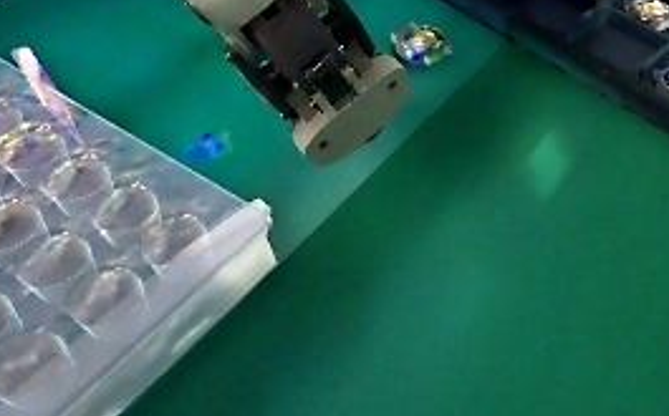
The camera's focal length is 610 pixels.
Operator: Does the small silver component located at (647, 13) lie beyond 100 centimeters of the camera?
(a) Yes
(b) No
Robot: (b) No
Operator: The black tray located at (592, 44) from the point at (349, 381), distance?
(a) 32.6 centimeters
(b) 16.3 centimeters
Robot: (a) 32.6 centimeters
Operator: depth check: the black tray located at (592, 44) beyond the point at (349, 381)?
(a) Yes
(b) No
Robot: (a) Yes
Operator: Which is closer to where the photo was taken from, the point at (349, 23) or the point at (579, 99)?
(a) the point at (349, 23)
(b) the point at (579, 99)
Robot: (a) the point at (349, 23)
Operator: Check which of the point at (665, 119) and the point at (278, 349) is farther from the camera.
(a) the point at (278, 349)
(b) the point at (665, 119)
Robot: (b) the point at (665, 119)
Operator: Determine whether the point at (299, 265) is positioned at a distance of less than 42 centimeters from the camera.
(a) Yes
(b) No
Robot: (a) Yes
